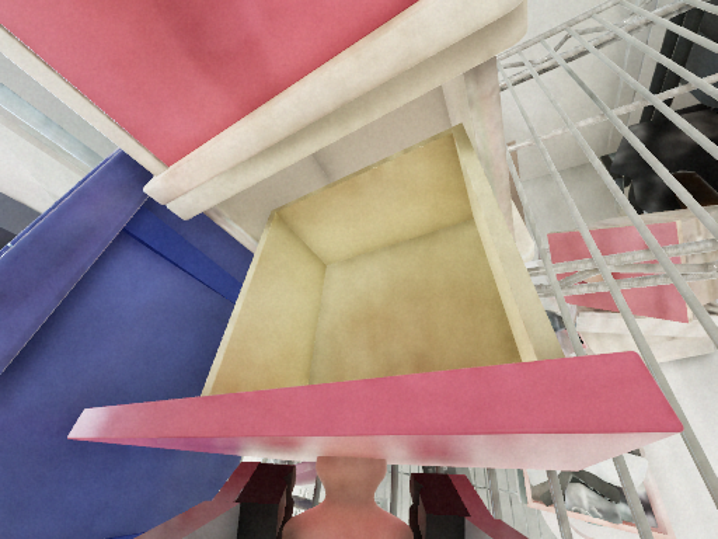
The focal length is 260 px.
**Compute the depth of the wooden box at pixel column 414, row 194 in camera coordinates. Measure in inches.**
5.6 inches

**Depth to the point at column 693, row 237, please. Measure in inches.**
9.2 inches

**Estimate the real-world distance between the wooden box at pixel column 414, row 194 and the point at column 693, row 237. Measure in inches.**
11.1 inches

